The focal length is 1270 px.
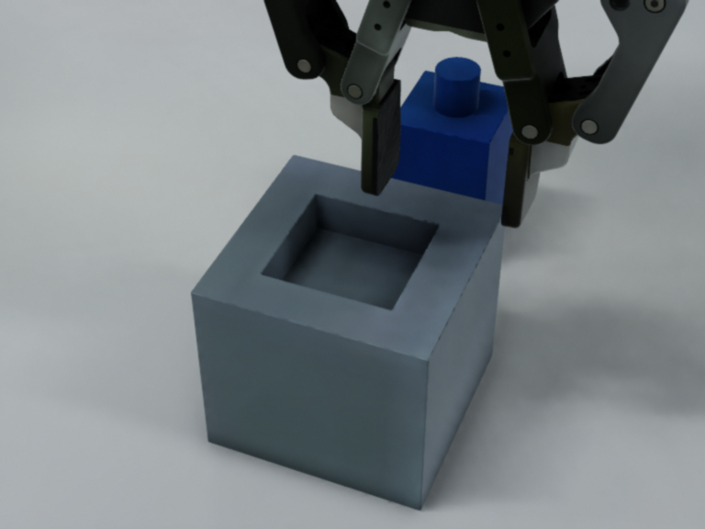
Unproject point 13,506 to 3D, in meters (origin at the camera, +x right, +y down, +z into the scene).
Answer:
(-0.129, 0.092, 0.480)

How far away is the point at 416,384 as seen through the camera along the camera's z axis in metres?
0.436

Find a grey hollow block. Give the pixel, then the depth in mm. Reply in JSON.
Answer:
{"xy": [377, 362], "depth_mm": 436}

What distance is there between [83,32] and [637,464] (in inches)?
16.64

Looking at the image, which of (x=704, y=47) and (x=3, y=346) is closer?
(x=3, y=346)

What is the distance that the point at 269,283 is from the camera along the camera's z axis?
0.455m

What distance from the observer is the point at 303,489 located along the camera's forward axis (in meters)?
0.487

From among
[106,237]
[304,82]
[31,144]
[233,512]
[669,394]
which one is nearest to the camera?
[233,512]

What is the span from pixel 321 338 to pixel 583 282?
0.588 feet

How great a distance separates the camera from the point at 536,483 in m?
0.489

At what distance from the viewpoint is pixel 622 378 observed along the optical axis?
1.743ft

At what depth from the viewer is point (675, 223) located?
60.8cm

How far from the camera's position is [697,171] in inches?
25.16

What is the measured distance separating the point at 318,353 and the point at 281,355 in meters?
0.016

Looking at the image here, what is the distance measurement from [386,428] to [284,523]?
57 mm

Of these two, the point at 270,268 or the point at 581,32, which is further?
the point at 581,32

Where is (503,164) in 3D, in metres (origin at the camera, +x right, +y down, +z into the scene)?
(0.068, -0.045, 0.578)

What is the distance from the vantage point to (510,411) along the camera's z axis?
517mm
